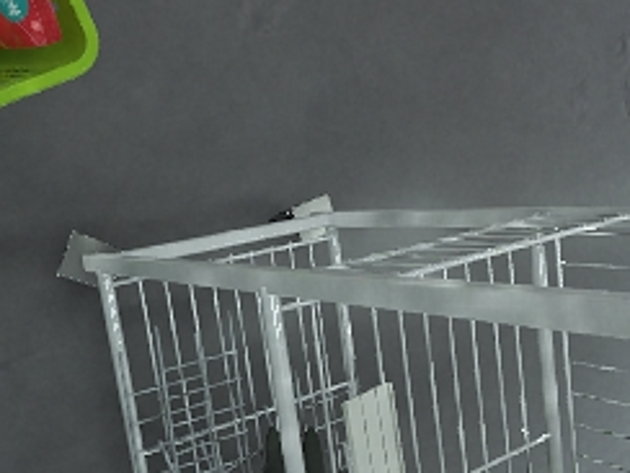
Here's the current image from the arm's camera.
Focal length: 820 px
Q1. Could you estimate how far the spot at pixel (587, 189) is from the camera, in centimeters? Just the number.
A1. 124.0

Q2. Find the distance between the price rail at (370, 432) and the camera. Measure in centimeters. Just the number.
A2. 53.4

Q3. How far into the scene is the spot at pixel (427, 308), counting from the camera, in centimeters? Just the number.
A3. 38.0

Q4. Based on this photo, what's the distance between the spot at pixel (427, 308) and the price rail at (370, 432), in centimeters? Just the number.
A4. 18.3

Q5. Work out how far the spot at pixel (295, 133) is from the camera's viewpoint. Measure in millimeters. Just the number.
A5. 940

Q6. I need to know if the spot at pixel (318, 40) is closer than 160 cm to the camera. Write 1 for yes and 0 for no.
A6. 1

